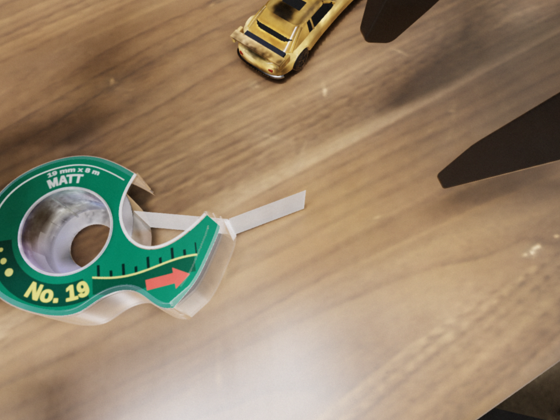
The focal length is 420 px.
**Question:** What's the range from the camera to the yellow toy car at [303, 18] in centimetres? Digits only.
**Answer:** 17.5

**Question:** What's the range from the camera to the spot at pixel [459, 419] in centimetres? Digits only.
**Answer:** 13.9

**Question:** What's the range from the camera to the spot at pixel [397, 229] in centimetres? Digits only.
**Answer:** 16.2

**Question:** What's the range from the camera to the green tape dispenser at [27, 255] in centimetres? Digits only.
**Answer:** 14.0

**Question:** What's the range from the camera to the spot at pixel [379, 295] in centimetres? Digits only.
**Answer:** 15.3

